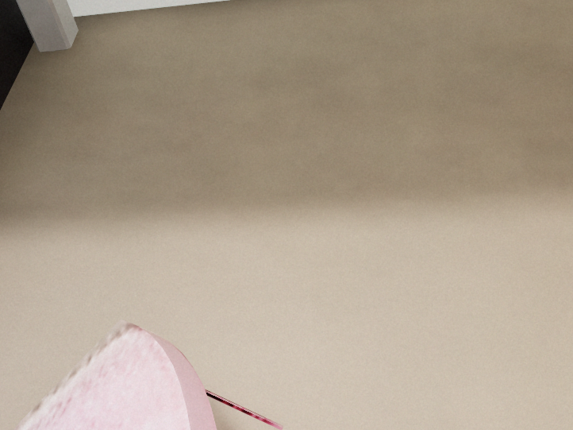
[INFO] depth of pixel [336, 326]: 85.8 cm
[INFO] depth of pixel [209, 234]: 97.1 cm
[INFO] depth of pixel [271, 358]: 84.5 cm
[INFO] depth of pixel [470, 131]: 101.4 cm
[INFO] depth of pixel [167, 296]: 92.1 cm
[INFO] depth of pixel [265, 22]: 123.6 cm
